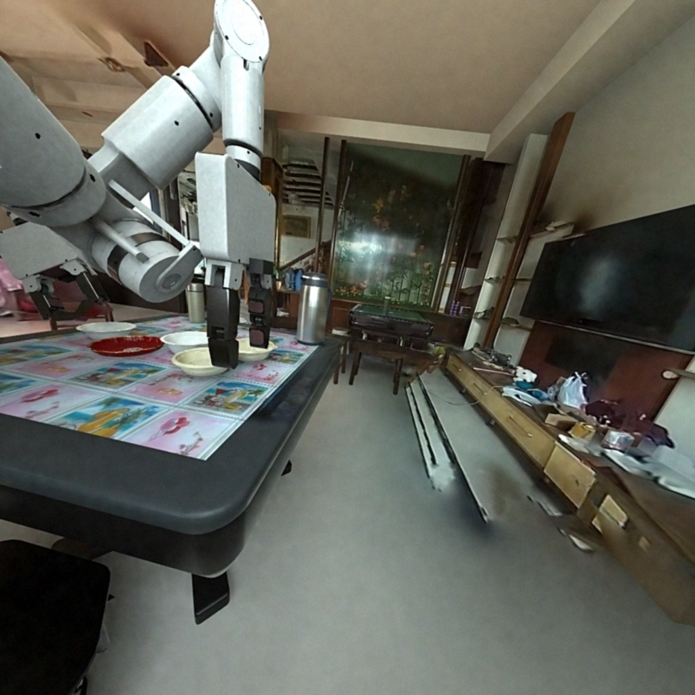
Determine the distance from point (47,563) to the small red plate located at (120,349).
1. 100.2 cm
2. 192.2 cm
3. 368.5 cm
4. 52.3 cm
4

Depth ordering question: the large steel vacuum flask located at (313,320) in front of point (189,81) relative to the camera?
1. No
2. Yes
1

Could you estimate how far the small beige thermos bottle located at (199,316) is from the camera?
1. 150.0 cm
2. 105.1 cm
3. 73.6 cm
2

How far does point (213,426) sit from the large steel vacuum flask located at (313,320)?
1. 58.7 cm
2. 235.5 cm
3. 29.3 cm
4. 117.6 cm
1

